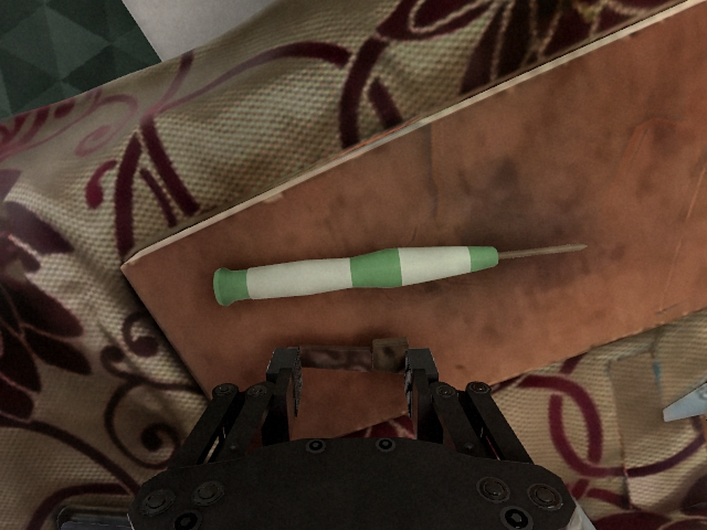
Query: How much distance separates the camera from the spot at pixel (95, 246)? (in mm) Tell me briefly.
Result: Around 187 mm.
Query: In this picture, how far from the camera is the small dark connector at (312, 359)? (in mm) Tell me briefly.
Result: Roughly 163 mm from the viewpoint.
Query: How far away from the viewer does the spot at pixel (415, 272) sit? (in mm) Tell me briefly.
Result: About 164 mm from the camera.
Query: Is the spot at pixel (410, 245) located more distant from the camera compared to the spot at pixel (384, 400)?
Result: no
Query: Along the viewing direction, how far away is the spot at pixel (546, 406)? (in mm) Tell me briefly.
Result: Somewhere near 224 mm.
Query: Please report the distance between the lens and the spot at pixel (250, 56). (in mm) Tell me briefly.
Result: 194 mm or so.
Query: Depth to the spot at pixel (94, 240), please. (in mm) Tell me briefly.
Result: About 187 mm from the camera.
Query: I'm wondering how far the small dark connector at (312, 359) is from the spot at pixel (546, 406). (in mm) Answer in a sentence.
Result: That's roughly 129 mm.
